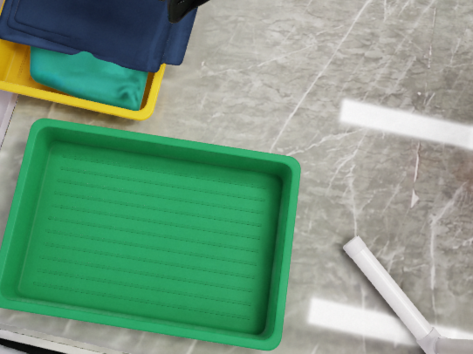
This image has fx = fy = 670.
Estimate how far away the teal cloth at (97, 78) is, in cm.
96.5
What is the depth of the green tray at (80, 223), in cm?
87.6
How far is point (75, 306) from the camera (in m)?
0.90
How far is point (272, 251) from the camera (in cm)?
93.5
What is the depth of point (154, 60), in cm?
94.8
